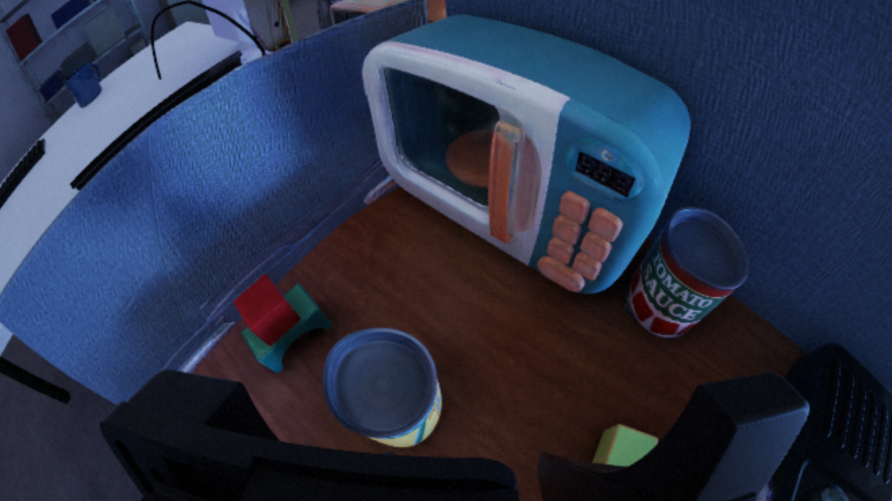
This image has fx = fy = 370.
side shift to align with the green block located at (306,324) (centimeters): left by 11.4
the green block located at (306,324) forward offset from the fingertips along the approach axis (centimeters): 10.8
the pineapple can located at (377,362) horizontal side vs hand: left
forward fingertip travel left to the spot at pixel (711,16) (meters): 0.090
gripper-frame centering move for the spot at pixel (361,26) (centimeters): left by 12.3; up by 26.9
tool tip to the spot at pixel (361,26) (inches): 17.3
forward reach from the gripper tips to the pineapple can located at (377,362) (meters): 0.072
